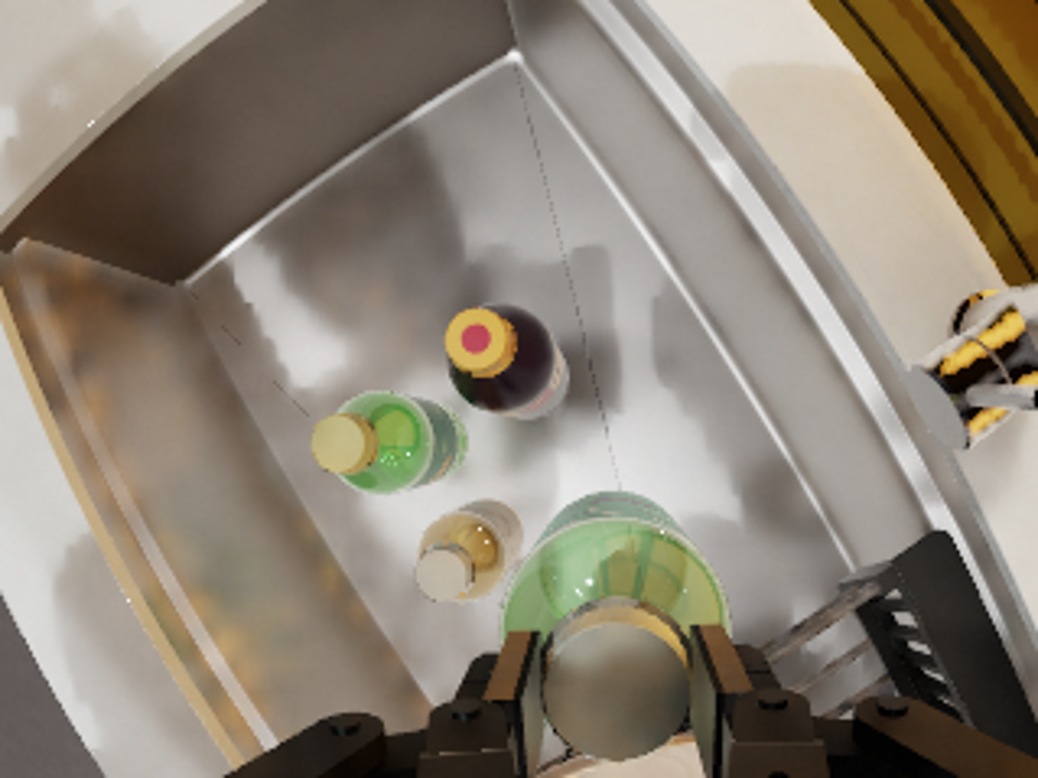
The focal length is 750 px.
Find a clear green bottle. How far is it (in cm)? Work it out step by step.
Location: (421, 450)
Edge pixels: (401, 394), (401, 491)
Span in the image = 491 - 394 = 97 px
Real span ≈ 5.6 cm
Depth = focal length · real span / span in the image = 750 · 5.6 / 97 = 43.3 cm
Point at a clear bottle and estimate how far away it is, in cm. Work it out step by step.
Location: (463, 525)
Edge pixels: (449, 514), (503, 579)
Span in the image = √((503 - 449)² + (579 - 514)²) = 85 px
Real span ≈ 5.1 cm
Depth = focal length · real span / span in the image = 750 · 5.1 / 85 = 45.0 cm
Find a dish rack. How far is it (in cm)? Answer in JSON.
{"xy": [942, 607], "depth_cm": 36.6}
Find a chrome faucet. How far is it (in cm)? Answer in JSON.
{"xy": [994, 362], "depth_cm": 25.5}
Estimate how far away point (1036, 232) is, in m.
0.319
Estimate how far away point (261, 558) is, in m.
0.496
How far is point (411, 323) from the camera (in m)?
0.577
